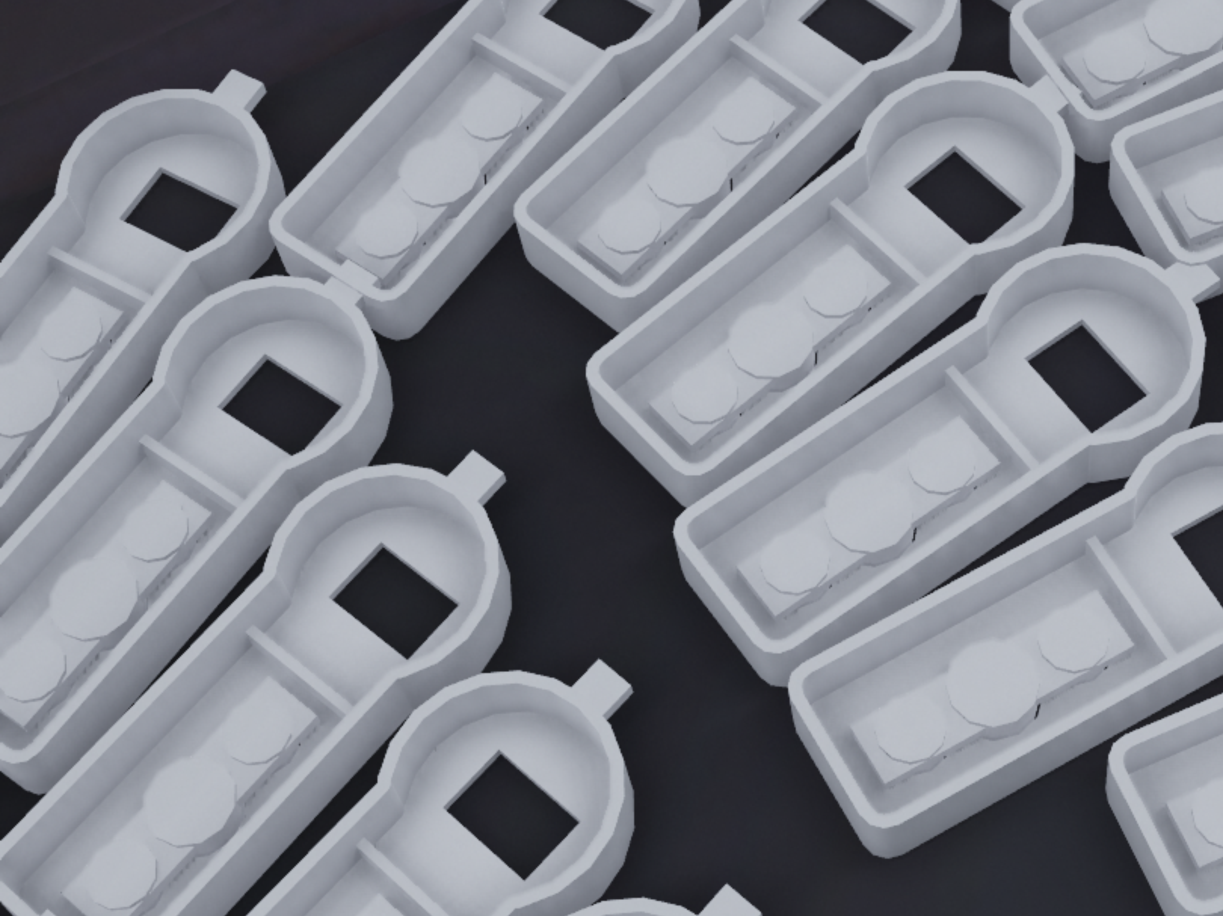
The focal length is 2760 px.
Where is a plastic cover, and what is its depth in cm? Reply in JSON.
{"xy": [790, 88], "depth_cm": 28.5}
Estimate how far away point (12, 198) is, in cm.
28.8
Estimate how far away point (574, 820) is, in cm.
24.8
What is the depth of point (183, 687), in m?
0.251
